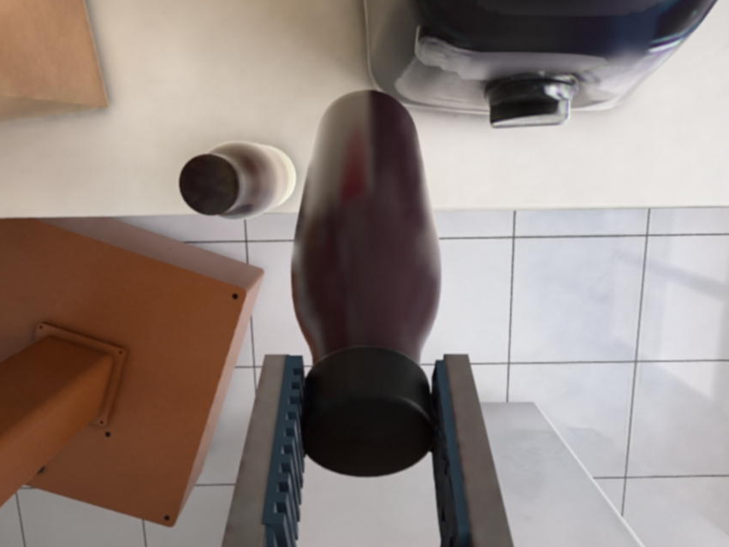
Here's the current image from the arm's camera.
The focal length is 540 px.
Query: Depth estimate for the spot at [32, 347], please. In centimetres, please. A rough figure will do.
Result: around 100 cm
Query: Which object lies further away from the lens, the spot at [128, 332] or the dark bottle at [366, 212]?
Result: the spot at [128, 332]
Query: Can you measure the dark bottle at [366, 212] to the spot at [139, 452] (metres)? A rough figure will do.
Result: around 1.15 m
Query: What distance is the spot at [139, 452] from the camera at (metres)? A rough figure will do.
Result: around 1.13 m
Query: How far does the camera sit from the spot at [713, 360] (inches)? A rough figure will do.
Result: around 54 in
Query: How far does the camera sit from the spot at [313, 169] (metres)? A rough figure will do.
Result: around 0.20 m
